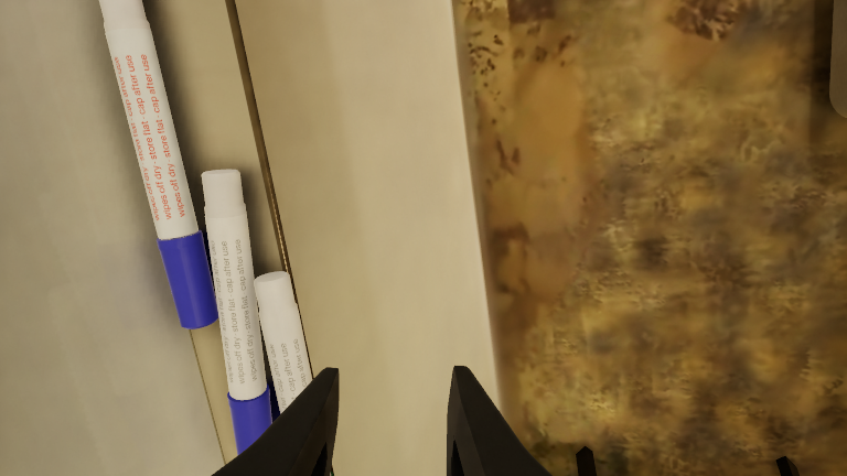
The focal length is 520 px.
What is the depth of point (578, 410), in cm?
109.1
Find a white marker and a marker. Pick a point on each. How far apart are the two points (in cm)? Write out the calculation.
White marker: pixel (274, 318), depth ≈ 20.9 cm
Marker: pixel (153, 139), depth ≈ 20.3 cm
Offset across the image ≈ 8.4 cm
Depth offset = 20.9 - 20.3 = 0.6 cm
Distance = sqrt(offset across the image^2 + depth offset^2) = sqrt(8.4^2 + 0.6^2) = 8.4 cm
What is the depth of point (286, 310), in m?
0.21
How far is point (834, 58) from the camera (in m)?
0.77
